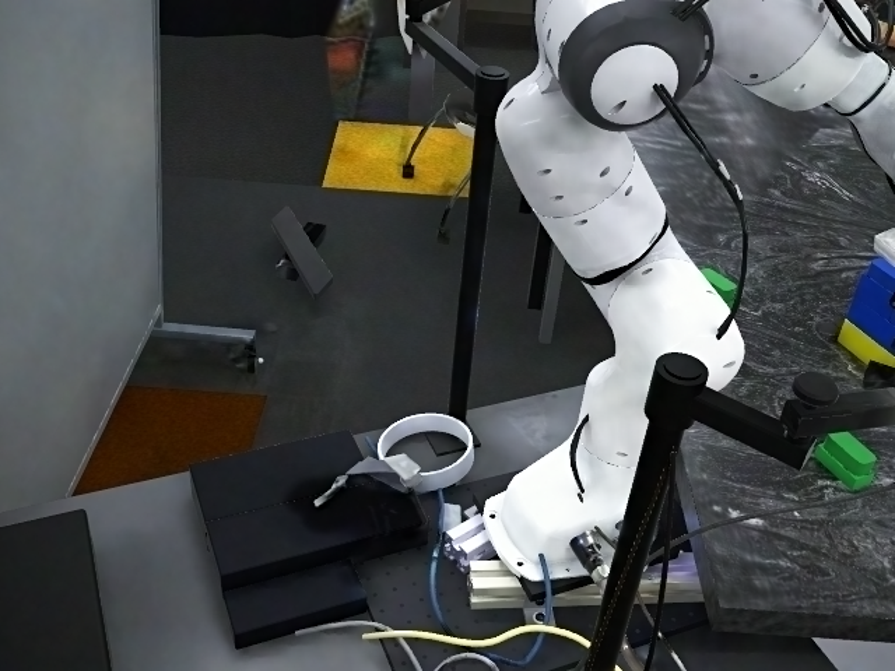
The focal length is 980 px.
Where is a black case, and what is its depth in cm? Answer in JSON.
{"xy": [320, 524], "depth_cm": 119.6}
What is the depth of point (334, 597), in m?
1.145
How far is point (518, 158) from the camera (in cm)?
86.2
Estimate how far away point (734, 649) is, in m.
1.165
